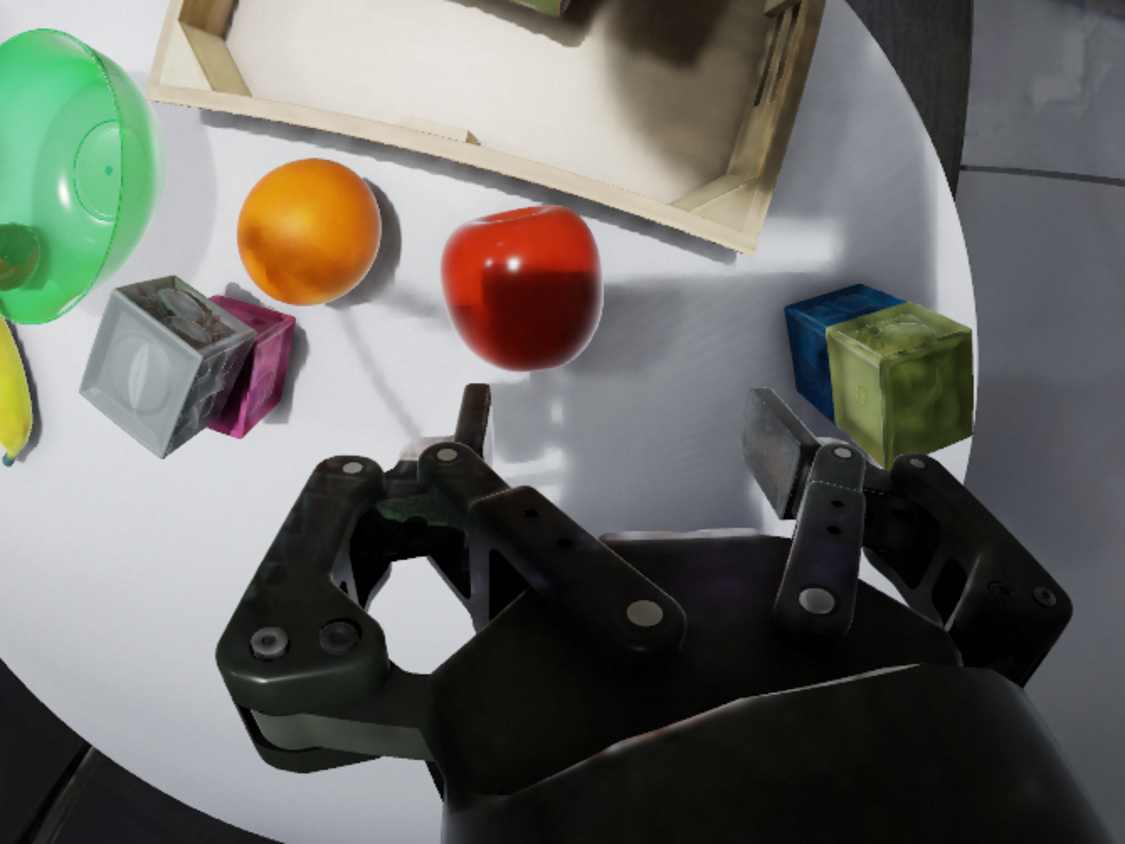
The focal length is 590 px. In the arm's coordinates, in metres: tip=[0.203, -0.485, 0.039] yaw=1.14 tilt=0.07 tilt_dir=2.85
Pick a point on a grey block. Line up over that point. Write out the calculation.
Grey block: at (162, 387)
Going straight down, the gripper lands at: (587, 328)
Offset right in the picture ≈ -0.178 m
Offset up in the picture ≈ -0.015 m
Picture right, in the arm's axes = (cos(yaw), sin(yaw)) = (cos(1.14), sin(1.14)) = (0.418, 0.909)
Picture up, in the arm's axes = (-sin(yaw), cos(yaw)) = (-0.909, 0.418)
Move = offset right * picture right + offset up * picture up = -0.178 * (0.418, 0.909) + (-0.015) * (-0.909, 0.418) = (-0.061, -0.168) m
Goal = tip + move = (0.203, -0.485) + (-0.061, -0.168) = (0.142, -0.653) m
Length of the move = sqrt((-0.061)^2 + (-0.168)^2) = 0.179 m
Lined up before the move (within 0.02 m)? 0.179 >= 0.02, so no
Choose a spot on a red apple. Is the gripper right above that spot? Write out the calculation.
Red apple: at (538, 279)
Going straight down, the gripper lands at: (587, 328)
Offset right in the picture ≈ -0.023 m
Offset up in the picture ≈ 0.023 m
Picture right, in the arm's axes = (cos(yaw), sin(yaw)) = (cos(1.14), sin(1.14)) = (0.418, 0.909)
Picture up, in the arm's axes = (-sin(yaw), cos(yaw)) = (-0.909, 0.418)
Move = offset right * picture right + offset up * picture up = -0.023 * (0.418, 0.909) + 0.023 * (-0.909, 0.418) = (-0.031, -0.011) m
Goal = tip + move = (0.203, -0.485) + (-0.031, -0.011) = (0.172, -0.496) m
Length of the move = sqrt((-0.031)^2 + (-0.011)^2) = 0.033 m
Lined up (within 0.02 m)? 0.033 >= 0.02, so no
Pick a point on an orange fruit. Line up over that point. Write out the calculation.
Orange fruit: at (327, 214)
Going straight down, the gripper lands at: (587, 328)
Offset right in the picture ≈ -0.112 m
Offset up in the picture ≈ 0.050 m
Picture right, in the arm's axes = (cos(yaw), sin(yaw)) = (cos(1.14), sin(1.14)) = (0.418, 0.909)
Picture up, in the arm's axes = (-sin(yaw), cos(yaw)) = (-0.909, 0.418)
Move = offset right * picture right + offset up * picture up = -0.112 * (0.418, 0.909) + 0.050 * (-0.909, 0.418) = (-0.092, -0.081) m
Goal = tip + move = (0.203, -0.485) + (-0.092, -0.081) = (0.111, -0.566) m
Length of the move = sqrt((-0.092)^2 + (-0.081)^2) = 0.123 m
Lined up before the move (within 0.02 m)? 0.123 >= 0.02, so no
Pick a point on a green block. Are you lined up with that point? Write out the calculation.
Green block: at (929, 358)
Going straight down, the gripper lands at: (587, 328)
Offset right in the picture ≈ 0.147 m
Offset up in the picture ≈ 0.005 m, ignoring height (the point only appears below the landing spot because of the viewpoint)
Picture right, in the arm's axes = (cos(yaw), sin(yaw)) = (cos(1.14), sin(1.14)) = (0.418, 0.909)
Picture up, in the arm's axes = (-sin(yaw), cos(yaw)) = (-0.909, 0.418)
Move = offset right * picture right + offset up * picture up = 0.147 * (0.418, 0.909) + 0.005 * (-0.909, 0.418) = (0.057, 0.136) m
Goal = tip + move = (0.203, -0.485) + (0.057, 0.136) = (0.260, -0.349) m
Length of the move = sqrt(0.057^2 + 0.136^2) = 0.147 m
Lined up (within 0.02 m)? 0.147 >= 0.02, so no
